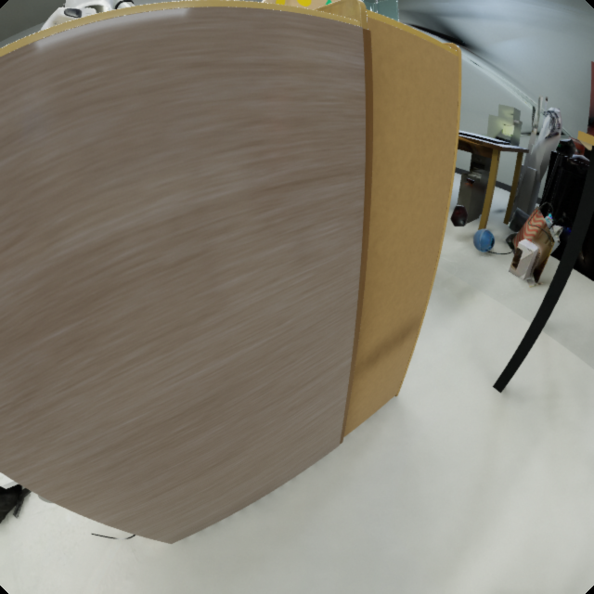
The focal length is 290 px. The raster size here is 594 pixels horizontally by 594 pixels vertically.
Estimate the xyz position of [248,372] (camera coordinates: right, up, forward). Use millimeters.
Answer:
(-66, -103, 376)

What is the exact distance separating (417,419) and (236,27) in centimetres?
104.7

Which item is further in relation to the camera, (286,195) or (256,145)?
(286,195)

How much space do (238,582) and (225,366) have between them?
0.678 metres

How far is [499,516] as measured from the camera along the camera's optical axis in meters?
0.516

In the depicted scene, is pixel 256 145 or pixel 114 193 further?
pixel 256 145

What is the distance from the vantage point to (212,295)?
11.19 inches

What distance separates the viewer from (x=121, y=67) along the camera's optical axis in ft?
0.431

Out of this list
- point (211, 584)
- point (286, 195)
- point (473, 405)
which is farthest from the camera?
point (473, 405)

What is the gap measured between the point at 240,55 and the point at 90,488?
582 millimetres

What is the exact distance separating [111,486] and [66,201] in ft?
1.388

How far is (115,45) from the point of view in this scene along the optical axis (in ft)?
0.387

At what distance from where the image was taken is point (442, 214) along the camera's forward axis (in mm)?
515

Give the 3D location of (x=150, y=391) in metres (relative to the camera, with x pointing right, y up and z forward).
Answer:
(-0.170, -0.109, 0.289)

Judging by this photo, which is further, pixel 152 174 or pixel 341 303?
pixel 341 303

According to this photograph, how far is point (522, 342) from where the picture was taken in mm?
735

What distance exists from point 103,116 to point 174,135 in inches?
2.38

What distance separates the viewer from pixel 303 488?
0.702 metres

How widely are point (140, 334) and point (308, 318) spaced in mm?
225

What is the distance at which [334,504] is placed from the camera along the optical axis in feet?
2.151

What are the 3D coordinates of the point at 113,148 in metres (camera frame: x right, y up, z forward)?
(-0.137, 0.112, 0.163)

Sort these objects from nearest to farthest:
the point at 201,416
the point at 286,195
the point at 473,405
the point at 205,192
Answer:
the point at 205,192, the point at 286,195, the point at 201,416, the point at 473,405

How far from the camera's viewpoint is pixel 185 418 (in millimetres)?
344
